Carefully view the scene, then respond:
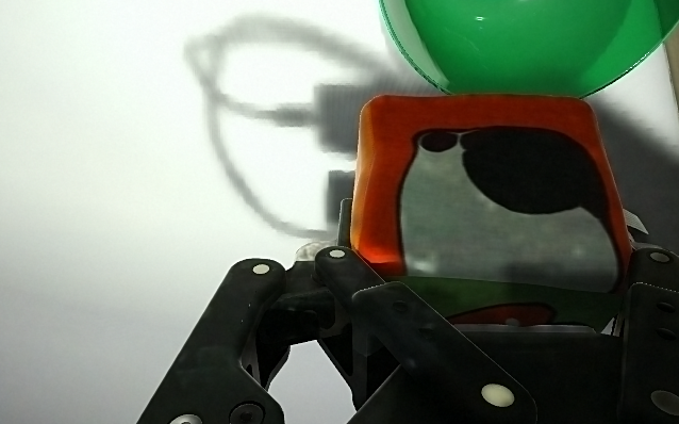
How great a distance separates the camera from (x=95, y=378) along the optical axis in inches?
19.83

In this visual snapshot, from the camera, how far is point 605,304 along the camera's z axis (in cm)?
12.3

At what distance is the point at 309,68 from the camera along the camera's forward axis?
330 mm

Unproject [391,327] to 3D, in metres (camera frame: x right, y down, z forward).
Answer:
(0.010, 0.022, 0.091)

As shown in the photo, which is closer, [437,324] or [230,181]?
[437,324]

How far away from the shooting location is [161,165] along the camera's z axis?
374mm

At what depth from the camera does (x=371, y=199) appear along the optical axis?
0.440ft

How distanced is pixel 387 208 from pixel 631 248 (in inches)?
2.53

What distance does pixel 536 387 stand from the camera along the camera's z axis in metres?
0.086

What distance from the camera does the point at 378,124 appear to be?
0.513ft

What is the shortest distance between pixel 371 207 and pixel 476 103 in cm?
5.5

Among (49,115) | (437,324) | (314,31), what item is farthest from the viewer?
(49,115)

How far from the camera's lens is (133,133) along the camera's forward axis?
1.185 feet

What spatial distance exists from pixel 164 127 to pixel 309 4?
0.141 meters

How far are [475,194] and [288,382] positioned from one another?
410mm

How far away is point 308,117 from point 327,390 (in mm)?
290

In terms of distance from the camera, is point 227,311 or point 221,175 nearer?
point 227,311

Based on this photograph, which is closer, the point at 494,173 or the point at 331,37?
the point at 494,173

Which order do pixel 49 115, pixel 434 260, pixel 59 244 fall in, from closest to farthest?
1. pixel 434 260
2. pixel 49 115
3. pixel 59 244

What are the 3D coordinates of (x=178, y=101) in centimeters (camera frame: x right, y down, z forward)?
(-11.8, -8.0, 34.7)

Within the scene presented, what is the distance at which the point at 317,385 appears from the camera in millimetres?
492

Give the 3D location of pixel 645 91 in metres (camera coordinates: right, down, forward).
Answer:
(0.209, -0.083, 0.327)
